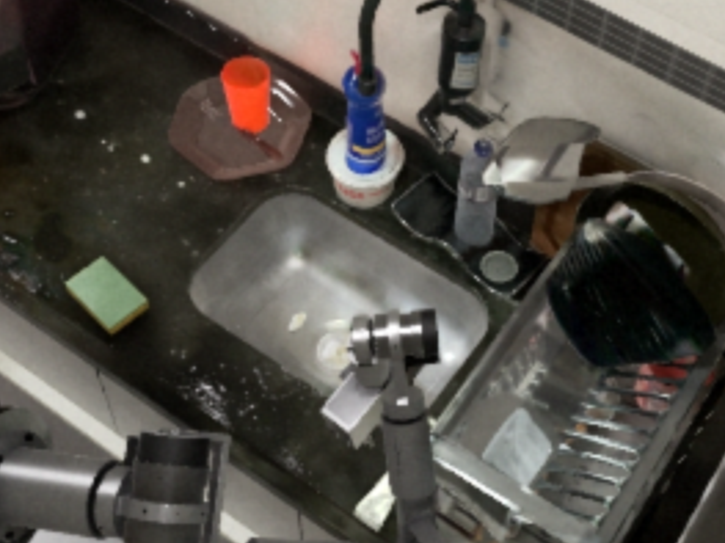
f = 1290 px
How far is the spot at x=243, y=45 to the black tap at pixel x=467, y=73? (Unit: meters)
About 0.5 m

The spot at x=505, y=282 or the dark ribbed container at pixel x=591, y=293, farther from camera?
The spot at x=505, y=282

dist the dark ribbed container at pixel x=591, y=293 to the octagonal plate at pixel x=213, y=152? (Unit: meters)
About 0.8 m

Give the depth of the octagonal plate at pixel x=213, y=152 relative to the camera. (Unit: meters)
About 2.1 m

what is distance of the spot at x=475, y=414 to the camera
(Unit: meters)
About 1.6 m

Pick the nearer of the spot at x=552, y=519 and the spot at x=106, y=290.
The spot at x=552, y=519

